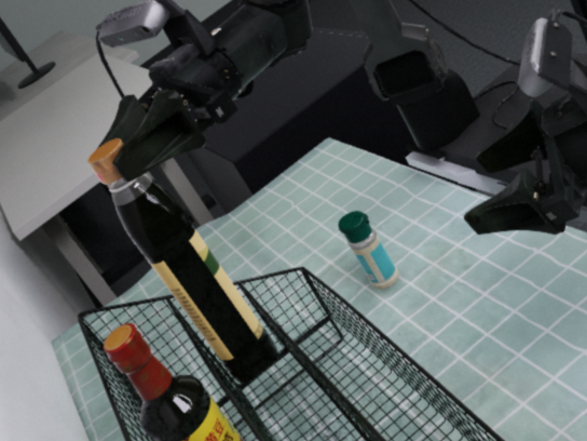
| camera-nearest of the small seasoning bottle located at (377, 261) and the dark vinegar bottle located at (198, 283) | The dark vinegar bottle. |
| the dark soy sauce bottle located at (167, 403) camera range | 645 mm. |
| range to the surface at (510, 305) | 873 mm. |
